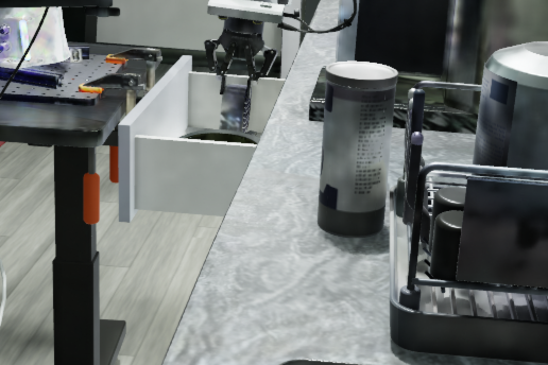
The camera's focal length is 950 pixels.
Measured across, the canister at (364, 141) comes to 7 cm.
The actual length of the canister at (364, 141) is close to 17 cm.
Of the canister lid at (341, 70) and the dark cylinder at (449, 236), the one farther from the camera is the canister lid.
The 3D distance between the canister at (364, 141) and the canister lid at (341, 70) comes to 8 cm.
